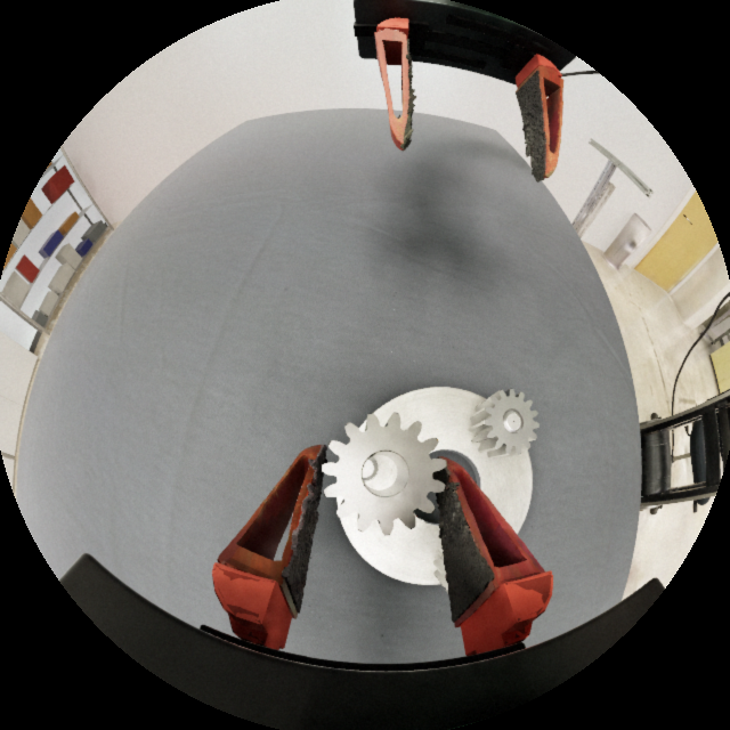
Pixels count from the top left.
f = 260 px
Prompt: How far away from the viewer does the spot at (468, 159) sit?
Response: Roughly 36.0 centimeters from the viewpoint.

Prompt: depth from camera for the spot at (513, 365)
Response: It's about 18.8 centimeters away.

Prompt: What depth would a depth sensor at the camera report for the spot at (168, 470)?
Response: 15.1 centimeters or so.

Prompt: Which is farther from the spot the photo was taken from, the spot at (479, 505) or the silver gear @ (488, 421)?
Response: That would be the silver gear @ (488, 421).

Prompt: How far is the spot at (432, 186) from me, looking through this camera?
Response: Looks like 29.7 centimeters.

